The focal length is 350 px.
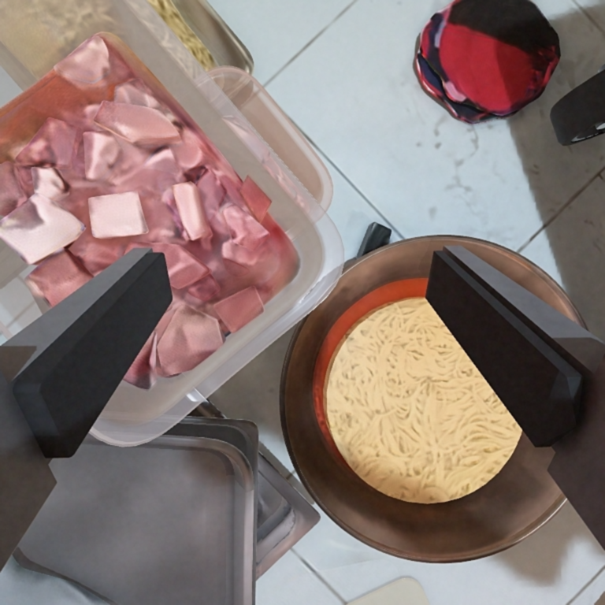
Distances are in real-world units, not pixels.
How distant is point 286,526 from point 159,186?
0.424m

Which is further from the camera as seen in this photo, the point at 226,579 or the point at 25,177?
the point at 226,579

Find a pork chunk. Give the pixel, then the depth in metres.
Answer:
(243, 233), 0.341 metres

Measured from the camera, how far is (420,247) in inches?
16.07

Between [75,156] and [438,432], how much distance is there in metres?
0.485

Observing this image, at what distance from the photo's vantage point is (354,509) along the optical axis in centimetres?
41.1

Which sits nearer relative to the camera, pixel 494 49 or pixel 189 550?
pixel 189 550

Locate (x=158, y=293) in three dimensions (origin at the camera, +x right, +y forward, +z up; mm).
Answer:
(-31, 76, 2)

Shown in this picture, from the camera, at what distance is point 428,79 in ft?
1.550

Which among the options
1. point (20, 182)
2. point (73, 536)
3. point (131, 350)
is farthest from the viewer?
point (73, 536)

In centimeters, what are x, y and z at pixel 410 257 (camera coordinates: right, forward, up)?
(12.9, 41.8, 5.3)

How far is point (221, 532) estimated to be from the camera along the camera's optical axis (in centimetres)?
39.0

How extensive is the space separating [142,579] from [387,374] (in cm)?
36.3

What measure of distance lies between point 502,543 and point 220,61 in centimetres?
68.4

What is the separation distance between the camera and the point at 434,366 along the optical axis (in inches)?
16.85

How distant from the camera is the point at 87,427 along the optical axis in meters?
0.049

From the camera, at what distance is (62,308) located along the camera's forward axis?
5.5cm

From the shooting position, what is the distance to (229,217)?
0.337 metres
